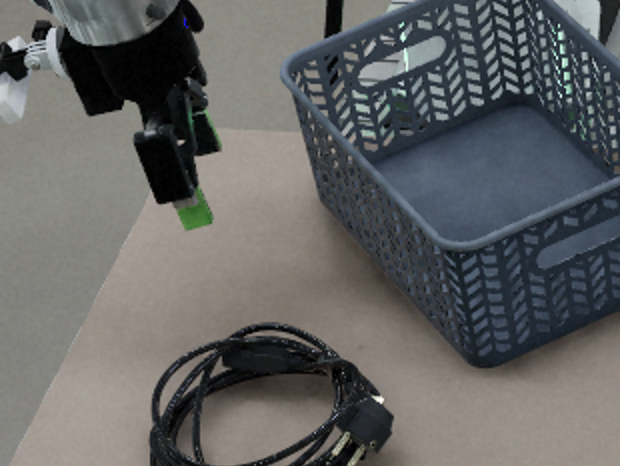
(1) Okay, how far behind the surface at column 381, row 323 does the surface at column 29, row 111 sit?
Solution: About 1.9 metres
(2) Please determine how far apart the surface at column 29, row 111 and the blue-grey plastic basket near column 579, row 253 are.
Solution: About 2.0 metres
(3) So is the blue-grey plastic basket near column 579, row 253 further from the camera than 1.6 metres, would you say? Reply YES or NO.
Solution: YES
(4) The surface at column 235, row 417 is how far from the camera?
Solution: About 2.7 metres
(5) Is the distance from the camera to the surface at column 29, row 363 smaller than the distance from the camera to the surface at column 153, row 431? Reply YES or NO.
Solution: NO
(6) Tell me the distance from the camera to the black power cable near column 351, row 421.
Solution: About 2.6 metres
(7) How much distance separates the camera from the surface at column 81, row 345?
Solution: About 2.8 metres
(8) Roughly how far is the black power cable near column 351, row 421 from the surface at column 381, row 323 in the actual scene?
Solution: About 0.2 metres
